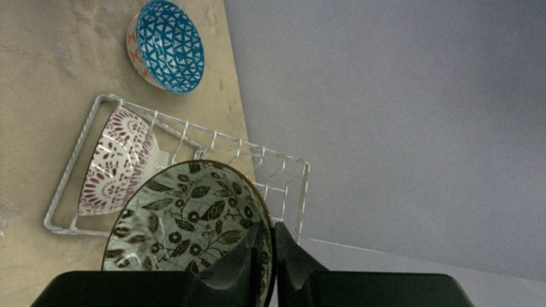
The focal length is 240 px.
> What is the separation between the fingertips and the white wire dish rack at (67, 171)? Give it in metres. Format: JSON
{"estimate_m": 0.253}
> What lateral offset do the fingertips have to make up to be aligned with the white bowl at (106, 184)? Give it in metres. Format: JSON Use signs: + is left.
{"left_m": 0.143}
> Give me the fingertip distance to the patterned bowl at (158, 61). Give it in metres. Format: JSON
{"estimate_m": 0.330}
> From the fingertips, how far forward (along the gripper axis) is the white bowl at (106, 184)? Give it in metres. Format: JSON
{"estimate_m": 0.061}
